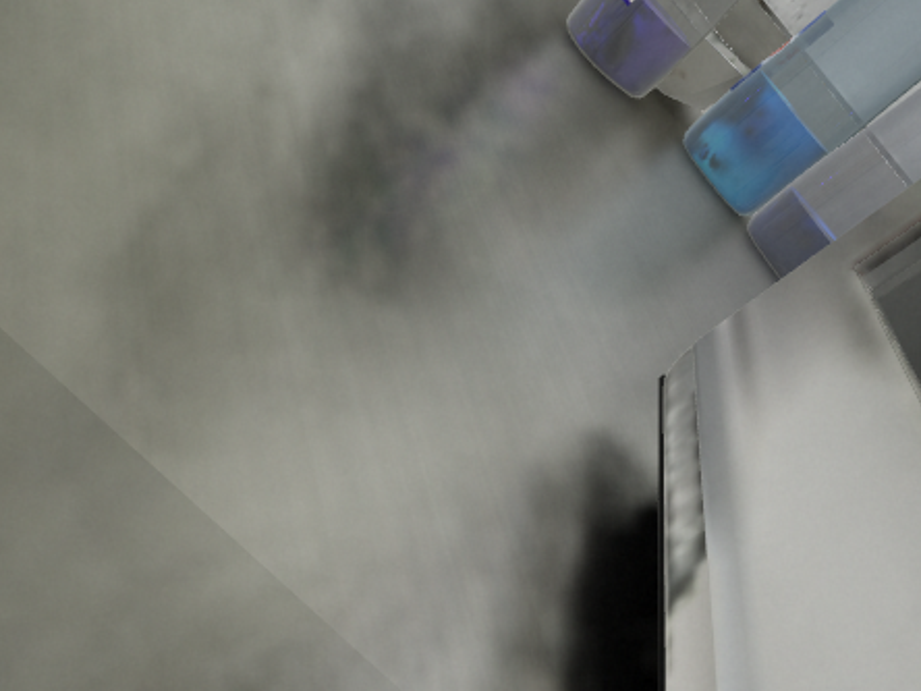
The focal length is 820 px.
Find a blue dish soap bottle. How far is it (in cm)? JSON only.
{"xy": [749, 144], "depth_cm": 57.9}
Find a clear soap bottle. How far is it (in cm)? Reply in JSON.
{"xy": [654, 7], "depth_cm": 52.0}
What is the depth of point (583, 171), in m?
0.387
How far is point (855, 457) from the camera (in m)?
0.142
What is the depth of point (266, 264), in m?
0.174
